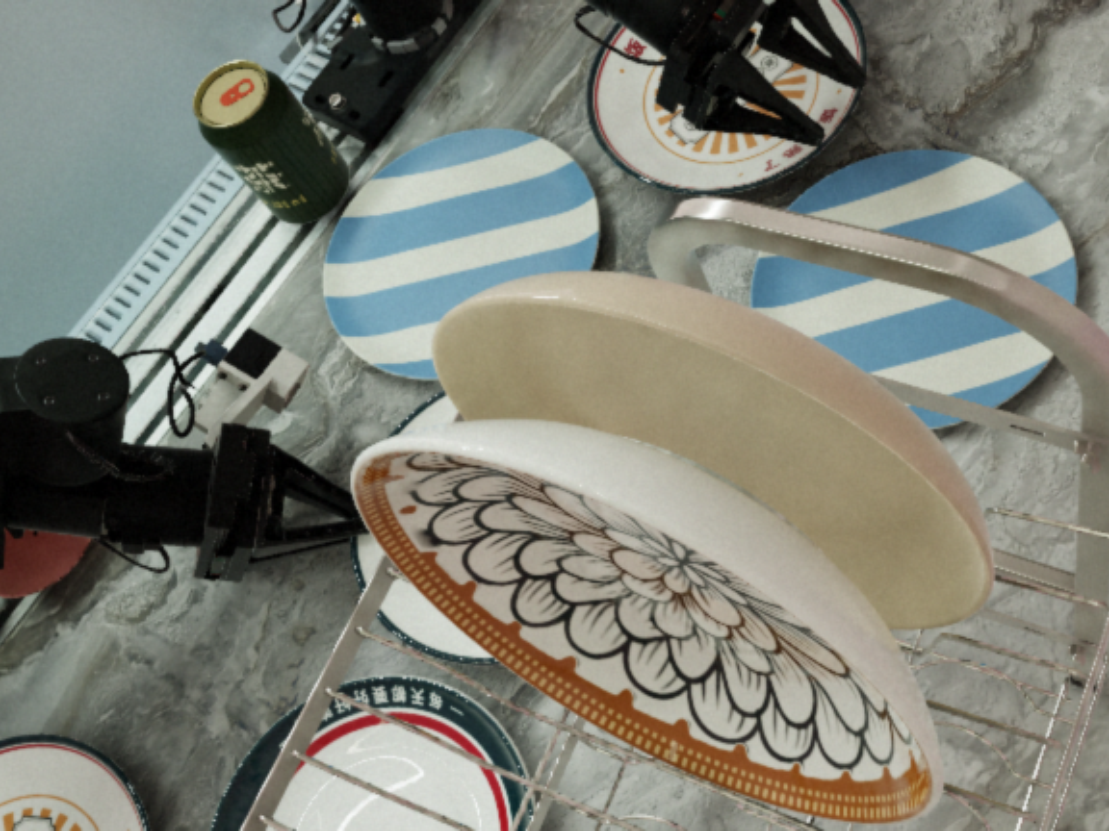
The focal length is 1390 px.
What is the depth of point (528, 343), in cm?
47.3
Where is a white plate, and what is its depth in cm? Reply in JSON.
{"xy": [749, 654], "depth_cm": 47.4}
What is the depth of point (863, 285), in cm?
88.4
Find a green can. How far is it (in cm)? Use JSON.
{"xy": [270, 118], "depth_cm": 92.7}
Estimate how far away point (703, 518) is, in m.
0.345
